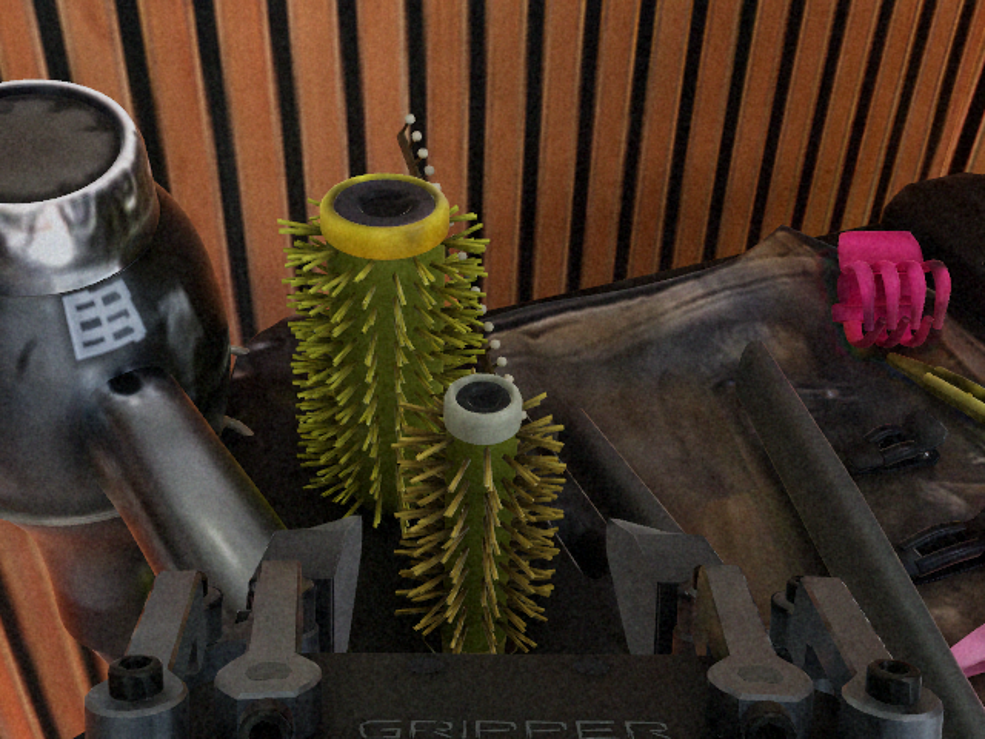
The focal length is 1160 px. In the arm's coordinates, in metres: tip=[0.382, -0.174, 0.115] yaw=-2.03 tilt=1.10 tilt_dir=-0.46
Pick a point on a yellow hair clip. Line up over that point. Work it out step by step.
Yellow hair clip: at (970, 396)
Spot straight below the gripper: (474, 737)
Error right in the image ≈ 0.185 m
Error up in the image ≈ 0.162 m
Image right, in the arm's axes = (cos(yaw), sin(yaw)) = (cos(-2.03), sin(-2.03)) = (-0.443, -0.896)
Image up, in the arm's axes = (-sin(yaw), cos(yaw)) = (0.896, -0.443)
Move = error right * image right + error up * image up = 0.185 * (-0.443, -0.896) + 0.162 * (0.896, -0.443) = (0.063, -0.238) m
Target = tip + move = (0.382, -0.174) + (0.063, -0.238) = (0.445, -0.412) m
Distance to move = sqrt(0.063^2 + (-0.238)^2) = 0.246 m
Lined up to begin with (within 0.02 m)? 0.246 >= 0.02, so no
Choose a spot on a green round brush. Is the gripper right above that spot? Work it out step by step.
Green round brush: at (388, 364)
Spot straight below the gripper: (474, 737)
Error right in the image ≈ -0.023 m
Error up in the image ≈ 0.073 m
Image right, in the arm's axes = (cos(yaw), sin(yaw)) = (cos(-2.03), sin(-2.03)) = (-0.443, -0.896)
Image up, in the arm's axes = (-sin(yaw), cos(yaw)) = (0.896, -0.443)
Move = error right * image right + error up * image up = -0.023 * (-0.443, -0.896) + 0.073 * (0.896, -0.443) = (0.076, -0.012) m
Target = tip + move = (0.382, -0.174) + (0.076, -0.012) = (0.458, -0.186) m
Distance to move = sqrt(0.076^2 + (-0.012)^2) = 0.077 m
Lined up (within 0.02 m)? 0.077 >= 0.02, so no
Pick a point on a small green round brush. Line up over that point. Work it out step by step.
Small green round brush: at (476, 499)
Spot straight below the gripper: (474, 737)
Error right in the image ≈ -0.001 m
Error up in the image ≈ 0.027 m
Image right, in the arm's axes = (cos(yaw), sin(yaw)) = (cos(-2.03), sin(-2.03)) = (-0.443, -0.896)
Image up, in the arm's axes = (-sin(yaw), cos(yaw)) = (0.896, -0.443)
Move = error right * image right + error up * image up = -0.001 * (-0.443, -0.896) + 0.027 * (0.896, -0.443) = (0.025, -0.011) m
Target = tip + move = (0.382, -0.174) + (0.025, -0.011) = (0.407, -0.185) m
Distance to move = sqrt(0.025^2 + (-0.011)^2) = 0.027 m
Lined up to begin with (within 0.02 m)? 0.027 >= 0.02, so no
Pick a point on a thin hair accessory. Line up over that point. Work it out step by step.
Thin hair accessory: at (411, 119)
Spot straight below the gripper: (474, 737)
Error right in the image ≈ -0.020 m
Error up in the image ≈ 0.163 m
Image right, in the arm's axes = (cos(yaw), sin(yaw)) = (cos(-2.03), sin(-2.03)) = (-0.443, -0.896)
Image up, in the arm's axes = (-sin(yaw), cos(yaw)) = (0.896, -0.443)
Move = error right * image right + error up * image up = -0.020 * (-0.443, -0.896) + 0.163 * (0.896, -0.443) = (0.155, -0.054) m
Target = tip + move = (0.382, -0.174) + (0.155, -0.054) = (0.537, -0.228) m
Distance to move = sqrt(0.155^2 + (-0.054)^2) = 0.164 m
Lined up to begin with (within 0.02 m)? 0.164 >= 0.02, so no
